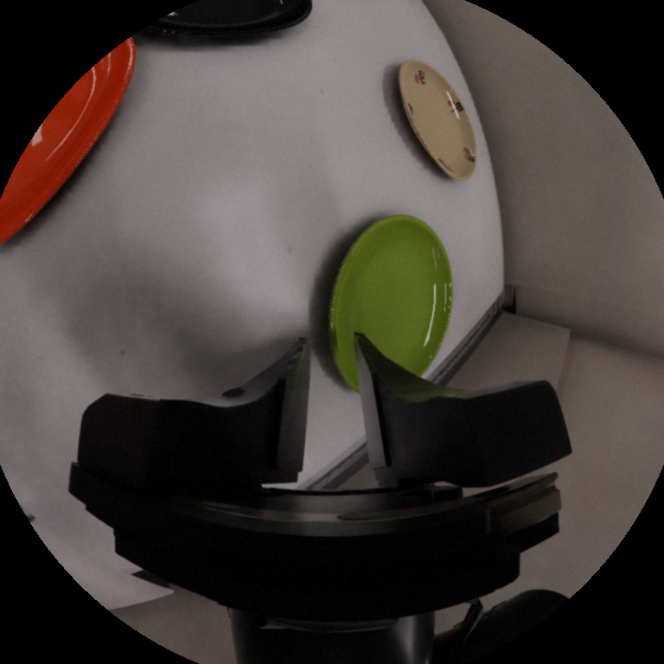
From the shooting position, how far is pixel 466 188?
0.783ft

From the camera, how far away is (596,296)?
251mm

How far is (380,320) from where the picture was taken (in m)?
0.19

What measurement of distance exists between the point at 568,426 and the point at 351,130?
40.0 centimetres

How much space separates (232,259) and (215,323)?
3.6cm

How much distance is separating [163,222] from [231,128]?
2.60 inches

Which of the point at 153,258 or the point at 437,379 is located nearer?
the point at 153,258

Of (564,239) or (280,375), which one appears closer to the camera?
(280,375)

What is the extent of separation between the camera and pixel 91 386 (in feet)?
0.28

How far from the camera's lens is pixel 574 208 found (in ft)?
0.73

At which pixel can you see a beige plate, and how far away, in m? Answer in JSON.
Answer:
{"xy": [420, 85], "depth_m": 0.154}

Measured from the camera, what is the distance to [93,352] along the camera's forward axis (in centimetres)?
8.6

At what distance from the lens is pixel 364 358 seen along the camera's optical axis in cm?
9.7

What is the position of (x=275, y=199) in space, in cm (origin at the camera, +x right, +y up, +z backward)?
(-3.3, 7.7, -12.6)

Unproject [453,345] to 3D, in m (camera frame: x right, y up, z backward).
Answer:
(0.156, -0.017, -0.291)

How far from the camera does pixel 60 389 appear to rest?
74 mm

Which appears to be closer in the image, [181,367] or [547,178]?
[181,367]

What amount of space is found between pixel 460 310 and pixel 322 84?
11.12 inches
